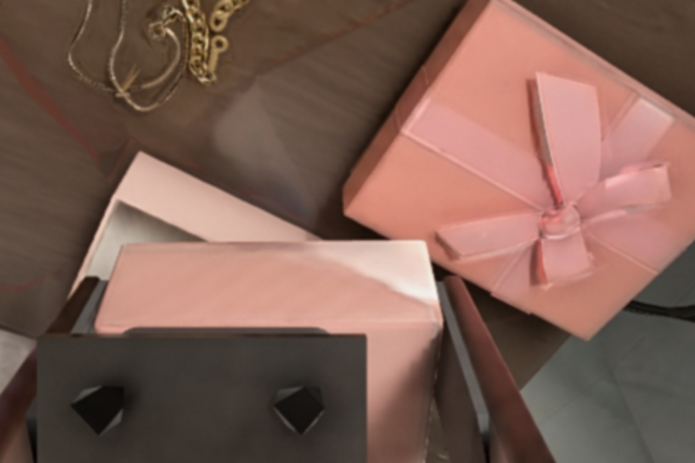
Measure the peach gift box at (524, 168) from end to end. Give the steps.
True size ≈ 9.3 cm
Opposite edges: (404, 92), (671, 262)
Size in pixels = √((671 - 404)² + (262 - 92)²) = 317 px
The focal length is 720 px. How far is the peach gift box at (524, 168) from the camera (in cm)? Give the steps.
Depth = focal length · true size / size in pixels = 720 · 9.3 / 317 = 21.1 cm
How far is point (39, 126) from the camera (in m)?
0.224
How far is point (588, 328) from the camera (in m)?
0.224
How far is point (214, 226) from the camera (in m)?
0.214
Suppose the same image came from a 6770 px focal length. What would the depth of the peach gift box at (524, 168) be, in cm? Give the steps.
Depth = focal length · true size / size in pixels = 6770 · 9.3 / 317 = 198.6 cm
